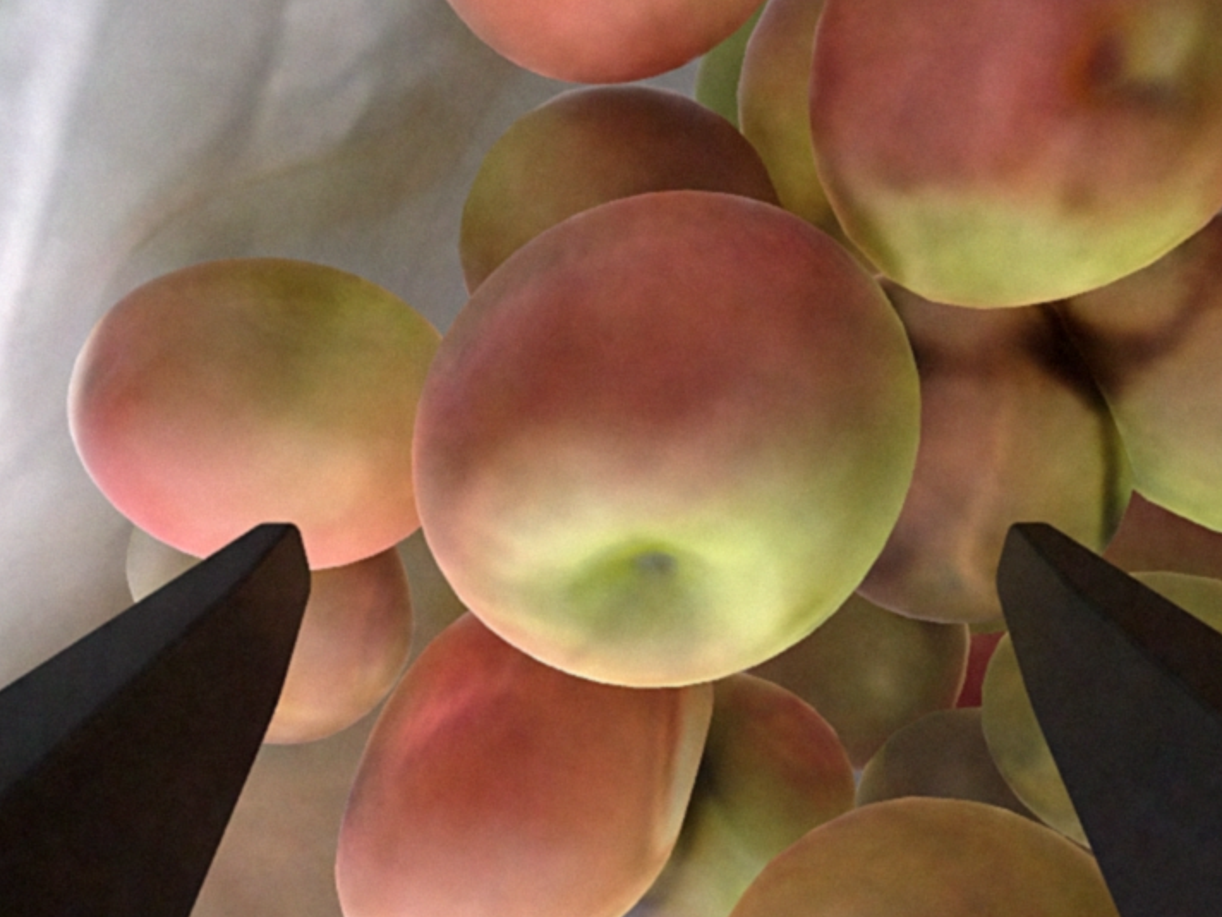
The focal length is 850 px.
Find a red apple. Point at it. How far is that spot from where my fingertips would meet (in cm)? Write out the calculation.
Where the fingertips would meet: pixel (653, 557), depth: about 10.6 cm
Red apple: pixel (474, 880), depth: about 12.7 cm
Ahead = object depth - fingertip depth = 12.7 - 10.6 = 2.1 cm
Right of the fingertips: about -2.7 cm
Down from the fingertips: about 5.2 cm
Straight-line distance = sqrt(ahead^2 + right^2 + down^2) = sqrt(2.1^2 + (-2.7)^2 + 5.2^2) = 6.2 cm
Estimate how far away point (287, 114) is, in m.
0.169
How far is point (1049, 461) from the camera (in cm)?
14.7
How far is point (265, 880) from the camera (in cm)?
18.0
